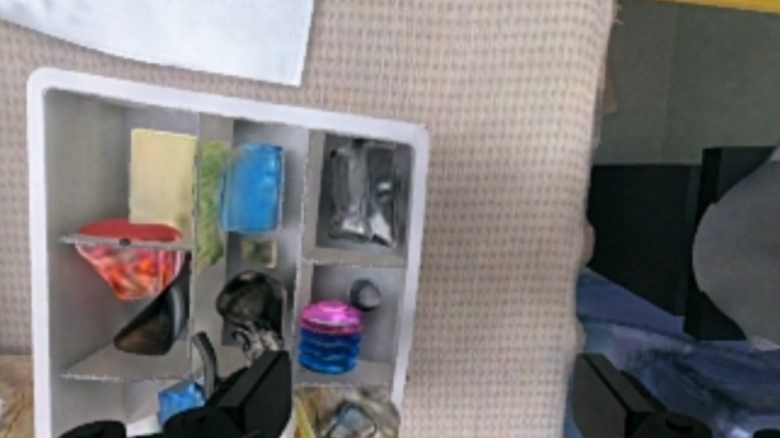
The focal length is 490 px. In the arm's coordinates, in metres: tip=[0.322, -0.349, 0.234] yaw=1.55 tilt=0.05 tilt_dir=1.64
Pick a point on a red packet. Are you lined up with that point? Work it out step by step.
Red packet: pixel (120, 266)
Where the gripper would land: (415, 266)
Error right in the picture ~ -0.126 m
Error up in the picture ~ 0.022 m
Picture right, in the arm's axes = (cos(yaw), sin(yaw)) = (cos(1.55), sin(1.55)) = (0.021, 1.000)
Picture up, in the arm's axes = (-sin(yaw), cos(yaw)) = (-1.000, 0.021)
Move = error right * picture right + error up * picture up = -0.126 * (0.021, 1.000) + 0.022 * (-1.000, 0.021) = (-0.025, -0.126) m
New position = tip + move = (0.322, -0.349) + (-0.025, -0.126) = (0.297, -0.475) m
Length of the move = sqrt((-0.025)**2 + (-0.126)**2) = 0.128 m
Lined up (within 0.02 m)? 0.128 >= 0.02, so no
